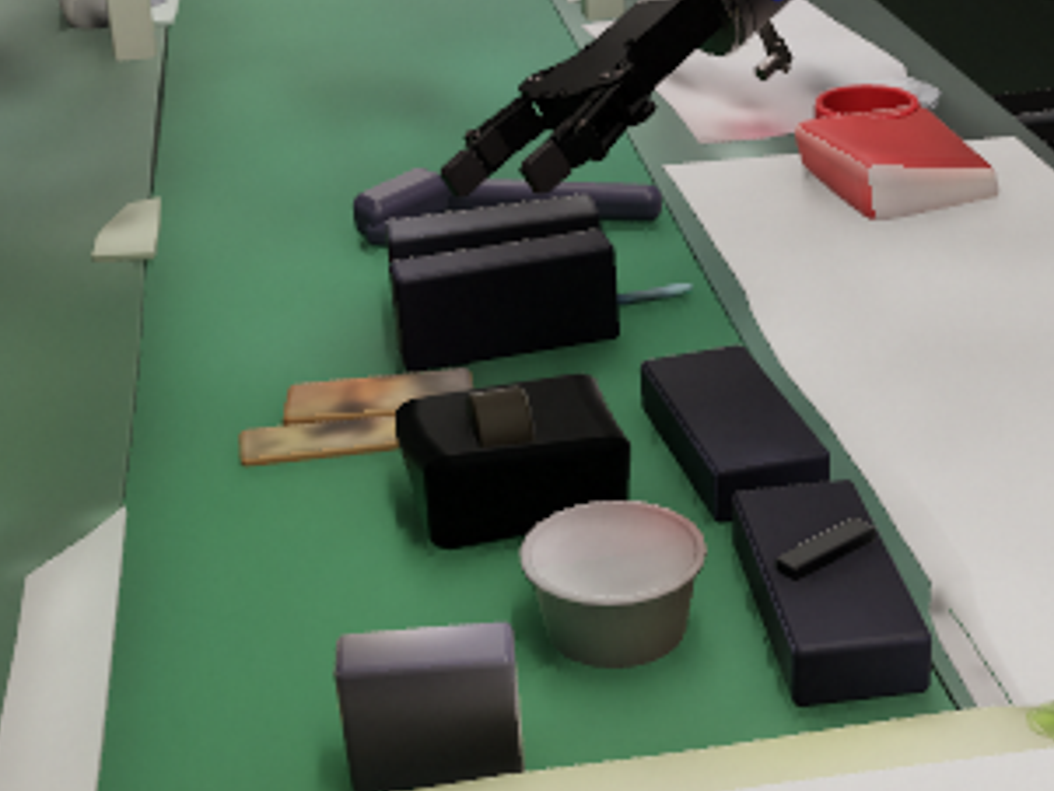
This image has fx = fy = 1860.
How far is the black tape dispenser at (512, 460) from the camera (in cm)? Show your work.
Actual size: about 11.3 cm
Edges: (410, 477), (629, 441)
Apparent size = sqrt((629 - 410)^2 + (477 - 441)^2) = 222 px
Depth = focal length * actual size / apparent size = 1860 * 11.3 / 222 = 94.7 cm
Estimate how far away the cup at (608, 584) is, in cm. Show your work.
Actual size: about 7.2 cm
Edges: (532, 584), (692, 584)
Apparent size = 692 - 532 = 160 px
Depth = focal length * actual size / apparent size = 1860 * 7.2 / 160 = 83.7 cm
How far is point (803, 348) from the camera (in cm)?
112.3
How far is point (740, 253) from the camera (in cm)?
125.5
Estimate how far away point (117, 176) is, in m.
1.469
